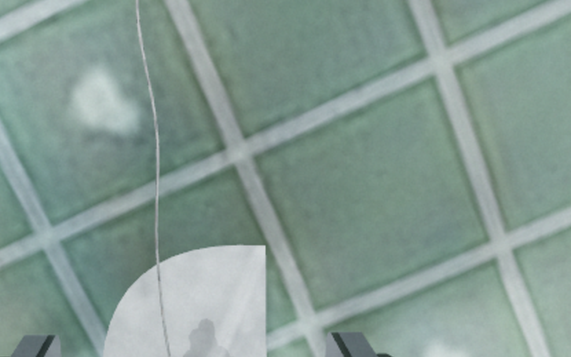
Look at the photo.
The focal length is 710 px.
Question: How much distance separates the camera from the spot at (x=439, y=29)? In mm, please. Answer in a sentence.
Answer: It's about 169 mm away.

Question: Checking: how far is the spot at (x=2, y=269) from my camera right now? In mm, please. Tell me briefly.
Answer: 164 mm, roughly.

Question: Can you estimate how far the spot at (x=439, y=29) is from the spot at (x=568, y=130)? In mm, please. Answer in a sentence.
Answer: They're about 39 mm apart.

